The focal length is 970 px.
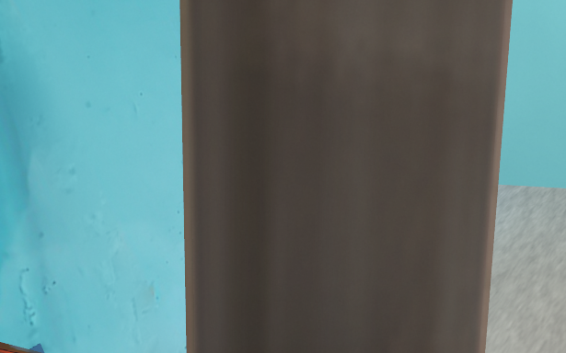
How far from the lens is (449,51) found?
10.1cm

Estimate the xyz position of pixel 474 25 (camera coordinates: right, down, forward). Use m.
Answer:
(0.019, -0.015, 0.100)

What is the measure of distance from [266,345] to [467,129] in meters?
0.032

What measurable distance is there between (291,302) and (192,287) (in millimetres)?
11

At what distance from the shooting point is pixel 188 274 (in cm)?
10.6

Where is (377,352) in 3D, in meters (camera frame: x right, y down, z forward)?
(0.011, 0.020, 0.109)

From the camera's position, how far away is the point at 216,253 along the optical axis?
0.345 ft

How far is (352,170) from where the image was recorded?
0.340ft

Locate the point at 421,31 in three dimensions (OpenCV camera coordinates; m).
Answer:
(0.014, -0.015, 0.100)

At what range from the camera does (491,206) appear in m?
0.106

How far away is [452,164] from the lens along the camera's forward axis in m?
0.104

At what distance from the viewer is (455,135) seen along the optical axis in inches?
4.06

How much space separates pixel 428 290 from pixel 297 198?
1.8 cm

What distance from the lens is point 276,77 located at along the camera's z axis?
101 millimetres

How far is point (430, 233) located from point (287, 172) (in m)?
0.017

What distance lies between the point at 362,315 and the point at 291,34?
32 mm

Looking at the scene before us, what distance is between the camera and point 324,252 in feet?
0.347
